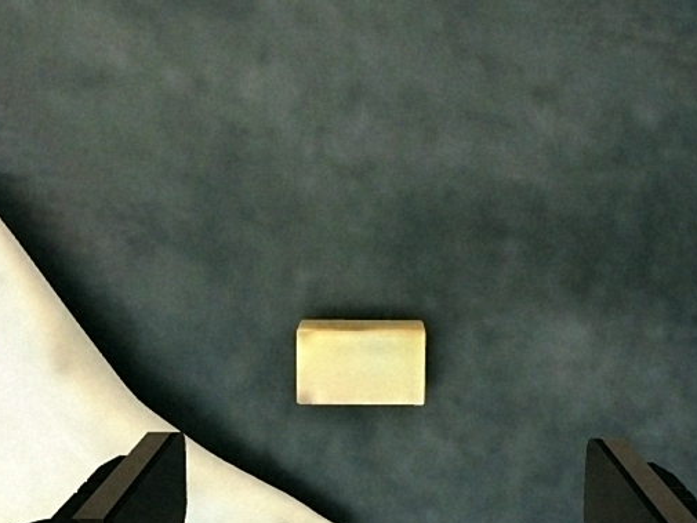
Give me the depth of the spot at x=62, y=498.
approx. 20.2 cm

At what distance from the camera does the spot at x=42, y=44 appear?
approx. 21.6 cm

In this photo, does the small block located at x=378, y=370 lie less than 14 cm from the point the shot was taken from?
nope

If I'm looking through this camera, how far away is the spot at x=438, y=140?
approx. 21.5 cm

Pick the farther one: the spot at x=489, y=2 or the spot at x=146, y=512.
the spot at x=489, y=2

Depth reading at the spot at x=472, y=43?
approx. 21.0 cm

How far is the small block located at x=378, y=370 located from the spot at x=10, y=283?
approx. 11.5 cm

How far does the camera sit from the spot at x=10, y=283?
approx. 20.4 cm

